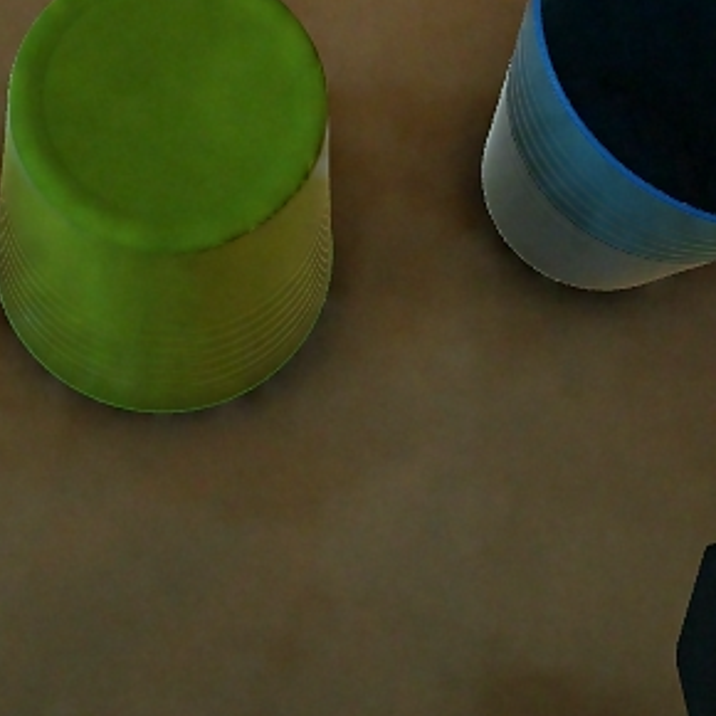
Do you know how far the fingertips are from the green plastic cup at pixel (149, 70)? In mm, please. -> around 114 mm
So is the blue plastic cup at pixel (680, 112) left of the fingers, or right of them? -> right
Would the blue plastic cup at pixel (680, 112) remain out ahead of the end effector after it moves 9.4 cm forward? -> yes
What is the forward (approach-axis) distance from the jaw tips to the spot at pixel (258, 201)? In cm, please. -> around 10 cm
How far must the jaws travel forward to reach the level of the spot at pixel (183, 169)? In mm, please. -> around 102 mm
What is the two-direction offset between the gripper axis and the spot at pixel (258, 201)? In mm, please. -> right 9 mm / down 13 mm
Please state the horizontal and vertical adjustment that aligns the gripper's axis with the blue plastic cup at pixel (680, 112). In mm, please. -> right 95 mm / down 21 mm
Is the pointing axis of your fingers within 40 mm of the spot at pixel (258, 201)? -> yes
